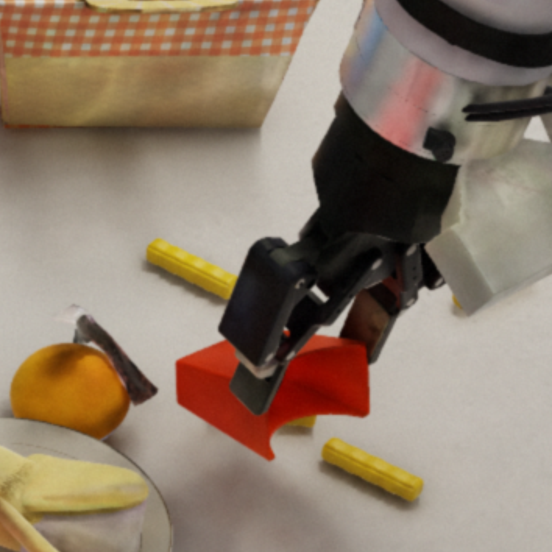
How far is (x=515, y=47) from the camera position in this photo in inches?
60.01

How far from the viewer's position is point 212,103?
196.8 cm

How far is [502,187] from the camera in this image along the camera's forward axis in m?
1.559

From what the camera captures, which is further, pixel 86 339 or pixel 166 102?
pixel 166 102

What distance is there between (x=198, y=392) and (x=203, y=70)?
0.290 metres

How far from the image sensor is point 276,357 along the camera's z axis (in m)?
1.640

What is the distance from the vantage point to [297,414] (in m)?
1.723

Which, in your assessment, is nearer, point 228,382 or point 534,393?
point 228,382

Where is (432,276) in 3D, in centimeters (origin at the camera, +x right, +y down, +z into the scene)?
(7.4, 0.0, 170.2)

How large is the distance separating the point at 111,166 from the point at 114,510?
1.139ft

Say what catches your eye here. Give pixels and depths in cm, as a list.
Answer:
- orange toy food (56, 385): 172.9 cm

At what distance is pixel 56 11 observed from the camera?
1.891 m

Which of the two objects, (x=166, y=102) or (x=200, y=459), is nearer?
(x=200, y=459)

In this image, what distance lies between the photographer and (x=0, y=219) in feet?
6.216

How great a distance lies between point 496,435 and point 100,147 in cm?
30.2

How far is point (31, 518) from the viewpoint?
1.635 metres

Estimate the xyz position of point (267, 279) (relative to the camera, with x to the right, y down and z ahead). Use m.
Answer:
(-0.004, 0.002, 1.596)

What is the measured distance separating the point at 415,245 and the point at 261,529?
17.0 centimetres
